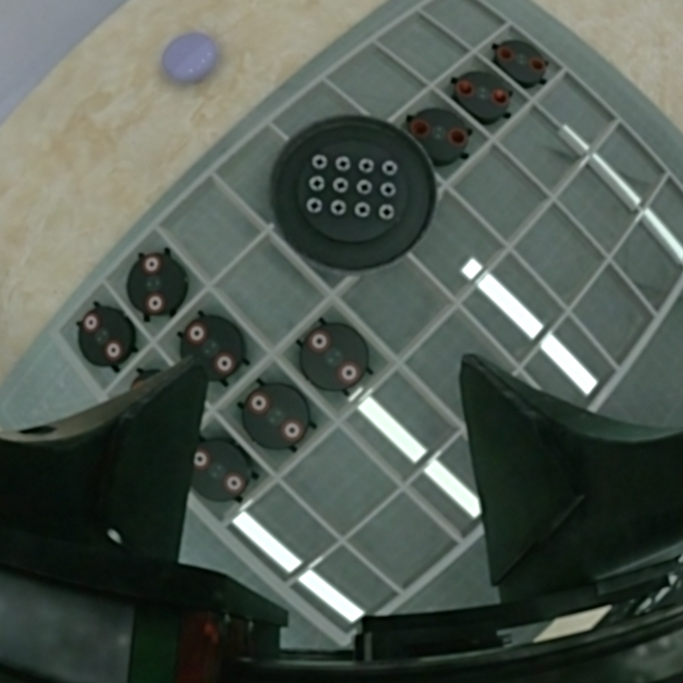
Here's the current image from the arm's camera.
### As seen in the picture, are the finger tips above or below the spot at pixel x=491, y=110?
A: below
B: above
A

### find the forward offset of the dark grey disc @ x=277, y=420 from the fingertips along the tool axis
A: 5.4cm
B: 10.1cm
A

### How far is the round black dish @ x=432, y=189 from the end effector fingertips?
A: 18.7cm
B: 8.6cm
A

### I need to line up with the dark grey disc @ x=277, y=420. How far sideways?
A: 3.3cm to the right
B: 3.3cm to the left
B

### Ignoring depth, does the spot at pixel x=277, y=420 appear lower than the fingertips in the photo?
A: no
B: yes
B

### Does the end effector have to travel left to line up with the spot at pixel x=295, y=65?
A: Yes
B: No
A

